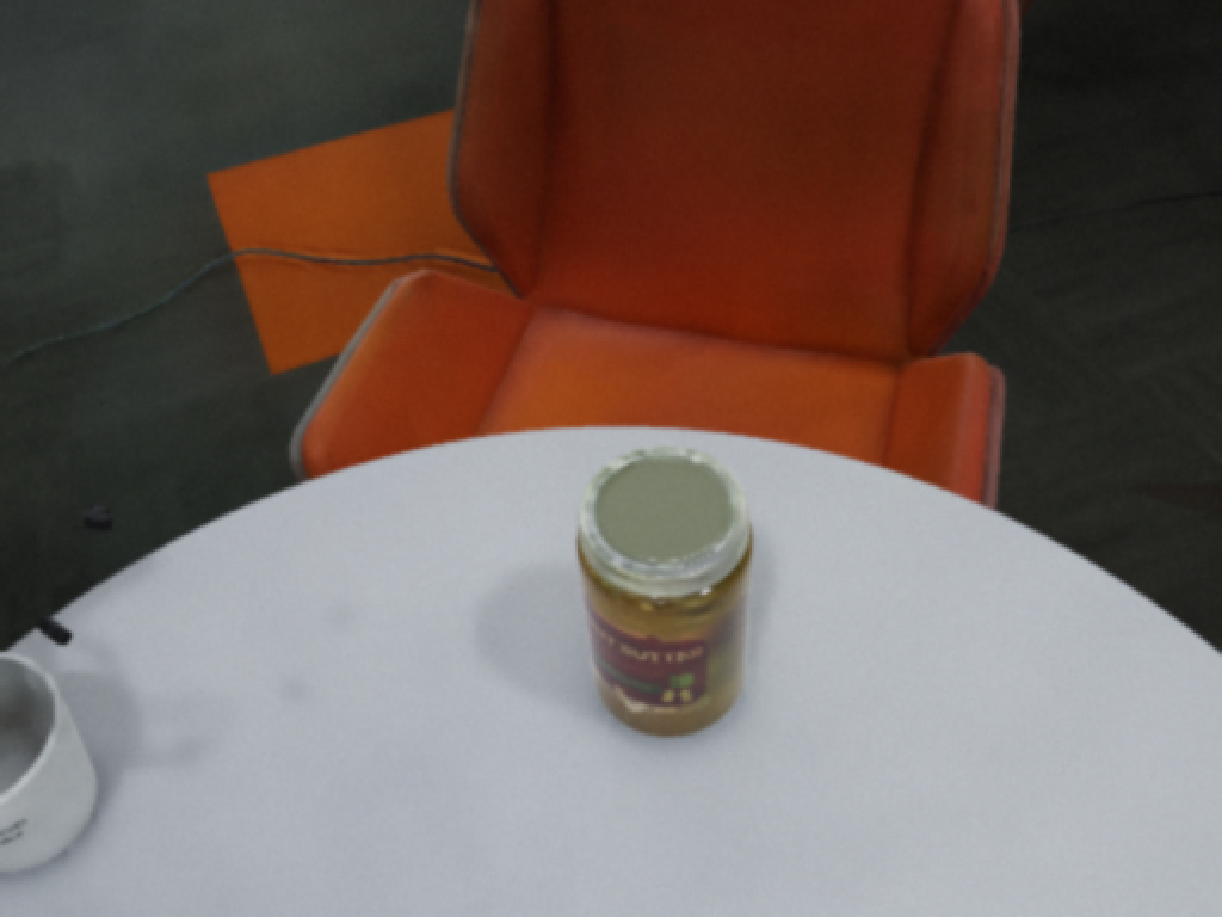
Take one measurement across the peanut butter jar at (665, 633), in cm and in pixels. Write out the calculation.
Physical span ≈ 8.5 cm
Endpoints: (587, 639), (748, 628)
Apparent span = √((748 − 587)² + (639 − 628)²) = 161 px
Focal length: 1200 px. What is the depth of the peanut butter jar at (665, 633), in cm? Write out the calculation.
Distance = focal length × physical span / apparent span = 1200 × 8.5 / 161 = 63.4 cm
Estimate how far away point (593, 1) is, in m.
1.187
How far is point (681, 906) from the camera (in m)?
0.611
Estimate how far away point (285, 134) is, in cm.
241.9
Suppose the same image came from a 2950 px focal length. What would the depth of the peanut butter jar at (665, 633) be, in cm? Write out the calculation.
Distance = focal length × physical span / apparent span = 2950 × 8.5 / 161 = 155.7 cm
